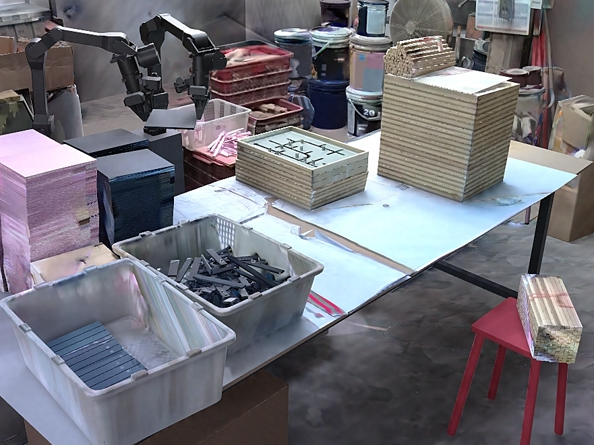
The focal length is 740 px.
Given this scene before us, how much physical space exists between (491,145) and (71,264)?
157.5 cm

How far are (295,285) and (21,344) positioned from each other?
67.1 cm

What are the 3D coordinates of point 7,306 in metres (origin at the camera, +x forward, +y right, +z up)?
(1.713, -0.666, -0.194)

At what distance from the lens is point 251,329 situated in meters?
1.858

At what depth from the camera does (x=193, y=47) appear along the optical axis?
2.385 metres

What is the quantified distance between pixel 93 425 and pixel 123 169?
2.793ft

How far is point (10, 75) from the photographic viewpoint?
2687 millimetres

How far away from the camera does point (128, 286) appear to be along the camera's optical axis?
1942 millimetres

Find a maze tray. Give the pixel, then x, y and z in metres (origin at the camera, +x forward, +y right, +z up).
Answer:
(357,155), at (2.706, 0.219, 0.243)

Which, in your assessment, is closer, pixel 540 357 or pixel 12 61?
pixel 540 357

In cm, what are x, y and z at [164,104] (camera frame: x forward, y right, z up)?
(270.1, -48.1, 42.7)

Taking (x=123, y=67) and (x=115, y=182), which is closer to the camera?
(x=115, y=182)

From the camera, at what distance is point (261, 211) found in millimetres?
2600

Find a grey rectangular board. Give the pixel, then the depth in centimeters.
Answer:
(176, 116), 247.3 centimeters

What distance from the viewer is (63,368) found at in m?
1.504

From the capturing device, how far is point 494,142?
274.8cm

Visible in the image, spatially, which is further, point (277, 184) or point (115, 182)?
point (277, 184)

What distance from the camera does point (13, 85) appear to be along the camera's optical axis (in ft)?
8.857

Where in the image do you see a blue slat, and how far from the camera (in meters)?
(102,349), 1.790 meters

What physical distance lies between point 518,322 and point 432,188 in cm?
59.8

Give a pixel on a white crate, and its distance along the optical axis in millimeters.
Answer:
(107, 298), 1918 millimeters
